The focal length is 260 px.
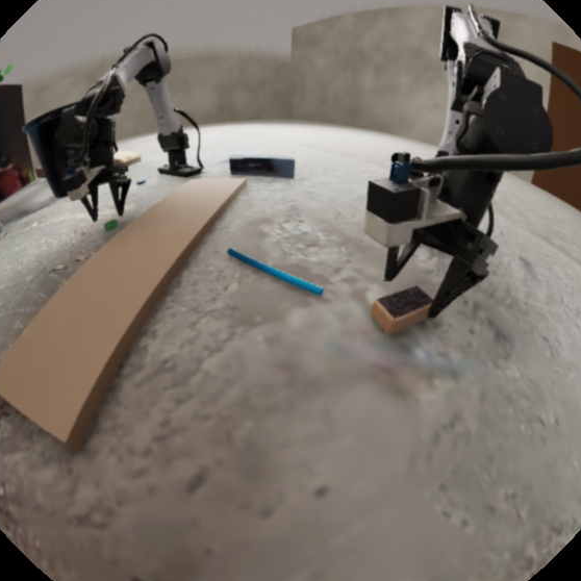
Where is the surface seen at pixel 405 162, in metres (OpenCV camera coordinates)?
(0.081, -0.089, 0.156)

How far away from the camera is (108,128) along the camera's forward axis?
13.79 inches

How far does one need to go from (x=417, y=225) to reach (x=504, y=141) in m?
0.093

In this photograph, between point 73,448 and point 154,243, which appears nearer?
point 73,448

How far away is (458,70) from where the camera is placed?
14.8cm

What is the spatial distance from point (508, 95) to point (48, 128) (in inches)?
45.01

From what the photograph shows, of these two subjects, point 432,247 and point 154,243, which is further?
point 432,247

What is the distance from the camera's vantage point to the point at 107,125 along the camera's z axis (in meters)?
0.345

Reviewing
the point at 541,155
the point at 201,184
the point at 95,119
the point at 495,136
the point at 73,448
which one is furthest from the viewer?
the point at 201,184

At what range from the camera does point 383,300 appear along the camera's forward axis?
271 mm

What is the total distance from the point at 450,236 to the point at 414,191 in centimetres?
6.7

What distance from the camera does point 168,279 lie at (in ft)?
1.007

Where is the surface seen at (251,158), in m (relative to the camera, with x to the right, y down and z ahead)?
(-0.115, -0.385, 0.695)

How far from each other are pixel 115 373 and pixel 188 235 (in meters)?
0.239

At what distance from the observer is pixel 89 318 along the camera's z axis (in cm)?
23.1

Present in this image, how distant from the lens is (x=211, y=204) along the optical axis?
0.481m

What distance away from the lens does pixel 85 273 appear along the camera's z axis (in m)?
0.294
